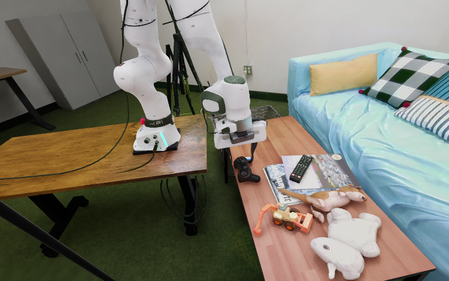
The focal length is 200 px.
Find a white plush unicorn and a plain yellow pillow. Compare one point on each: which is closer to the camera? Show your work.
White plush unicorn: at (344, 256), depth ~ 51.5 cm
Plain yellow pillow: at (327, 79), depth ~ 144.9 cm
Comparison: 51.5 < 144.9
Closer to the camera: white plush unicorn
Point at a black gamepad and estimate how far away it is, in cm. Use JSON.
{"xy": [239, 161], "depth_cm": 89.5}
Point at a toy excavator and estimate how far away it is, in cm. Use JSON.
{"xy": [293, 212], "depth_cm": 65.6}
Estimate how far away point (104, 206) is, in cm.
142.6
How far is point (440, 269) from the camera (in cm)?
67.8
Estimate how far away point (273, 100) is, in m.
2.50
